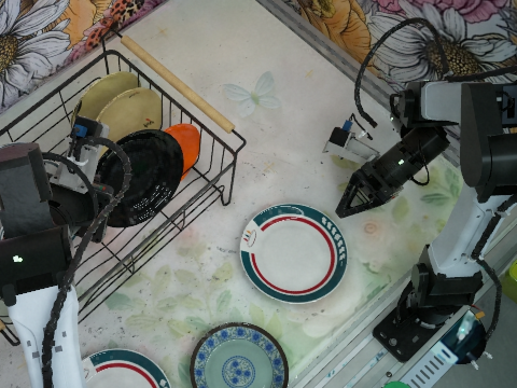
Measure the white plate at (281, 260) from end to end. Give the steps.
Actual size ≈ 17.8 cm
Endpoints: (240, 253), (347, 253)
Size in pixels = 347 - 240 = 107 px
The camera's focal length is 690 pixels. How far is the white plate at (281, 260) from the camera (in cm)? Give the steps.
Distance from the camera = focal length * actual size / size in pixels = 690 * 17.8 / 107 = 114.8 cm
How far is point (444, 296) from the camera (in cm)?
105.2
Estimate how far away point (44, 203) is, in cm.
70.4
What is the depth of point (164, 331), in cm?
111.9
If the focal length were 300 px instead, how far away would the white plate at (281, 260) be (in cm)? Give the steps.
Distance from the camera = focal length * actual size / size in pixels = 300 * 17.8 / 107 = 49.9 cm
